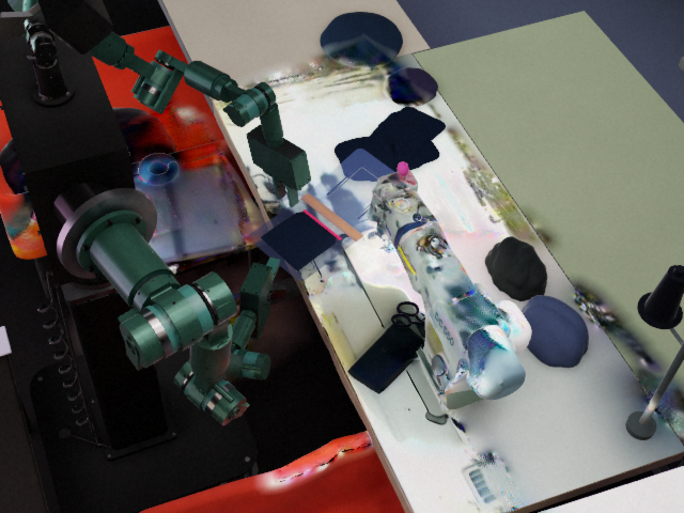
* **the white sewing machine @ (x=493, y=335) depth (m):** 1.9
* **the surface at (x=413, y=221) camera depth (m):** 2.1
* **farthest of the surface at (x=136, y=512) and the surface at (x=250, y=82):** surface at (x=250, y=82)
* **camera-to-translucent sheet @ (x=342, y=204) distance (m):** 2.4
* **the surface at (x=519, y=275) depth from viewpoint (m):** 2.2
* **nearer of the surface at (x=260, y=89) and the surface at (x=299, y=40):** surface at (x=260, y=89)
